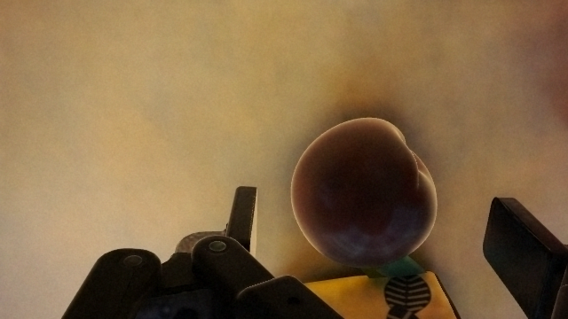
**To point the jaws dead-on at the surface at (548,26), how much should they move horizontally and vertically in the gripper's own frame, in centimeters? Count left and up as positive.**
-7.2, 5.6

**To point the jaws dead-on at the surface at (287,16), how much should they move horizontally and vertically in the gripper's own frame, in centimeters? Positive means left and up.**
2.8, 6.0

**To point the jaws dead-on at the surface at (489,312), how much should they move horizontally and vertically in the gripper's own frame, in centimeters? Positive means left and up.**
-6.8, -7.6

**What's the remaining forward stroke to the surface at (287,16), in centimeters?**
4.2

**remaining TCP advance to the surface at (489,312), in centimeters?**
4.1

**How far to go forward till I'm level with the surface at (548,26), in centimeters?**
4.1

